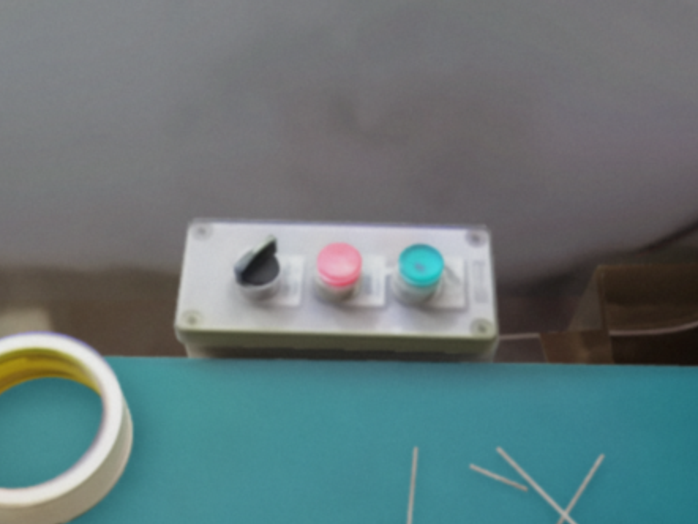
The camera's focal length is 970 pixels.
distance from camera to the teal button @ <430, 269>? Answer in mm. 520 mm
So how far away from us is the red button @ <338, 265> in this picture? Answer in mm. 519 mm
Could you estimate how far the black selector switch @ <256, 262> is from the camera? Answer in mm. 520 mm
